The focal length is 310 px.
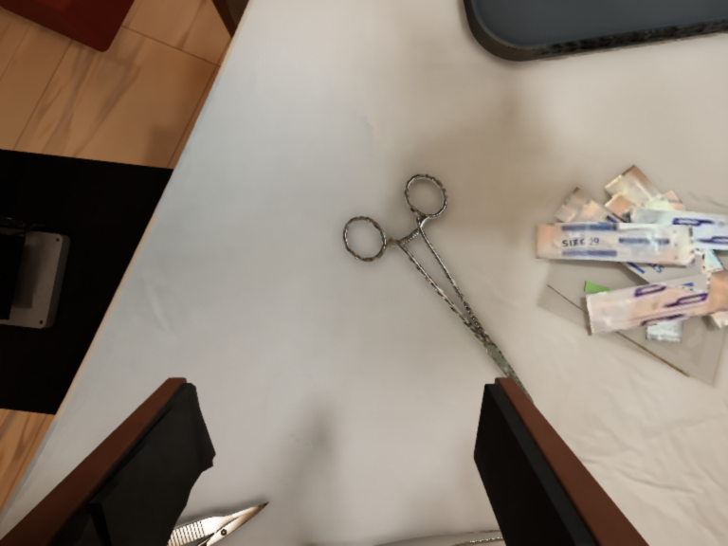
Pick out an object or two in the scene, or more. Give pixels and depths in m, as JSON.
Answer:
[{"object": "long flat packet", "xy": [714, 237], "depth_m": 0.195}, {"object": "scalpel handle", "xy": [209, 522], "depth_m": 0.183}]

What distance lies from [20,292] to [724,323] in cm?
91.0

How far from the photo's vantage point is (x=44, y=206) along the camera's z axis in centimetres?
57.4

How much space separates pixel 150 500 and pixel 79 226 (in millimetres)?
718

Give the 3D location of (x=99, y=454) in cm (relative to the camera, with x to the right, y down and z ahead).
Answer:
(-4.9, 3.3, 5.7)

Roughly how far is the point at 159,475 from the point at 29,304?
0.730 metres

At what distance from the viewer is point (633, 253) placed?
0.191 m

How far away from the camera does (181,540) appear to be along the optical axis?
182 mm

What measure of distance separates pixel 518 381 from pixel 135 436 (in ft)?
0.645

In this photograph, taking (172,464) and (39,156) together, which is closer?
(172,464)

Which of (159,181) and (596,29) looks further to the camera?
(159,181)

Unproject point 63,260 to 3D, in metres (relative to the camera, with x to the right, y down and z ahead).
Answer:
(-0.547, -0.023, 0.561)

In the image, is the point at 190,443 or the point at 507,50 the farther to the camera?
the point at 507,50

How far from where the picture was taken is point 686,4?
0.703 feet

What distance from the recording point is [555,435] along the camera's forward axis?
0.199ft

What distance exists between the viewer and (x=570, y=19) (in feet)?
0.699

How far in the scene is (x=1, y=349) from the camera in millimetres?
552

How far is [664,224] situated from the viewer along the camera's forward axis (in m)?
0.196
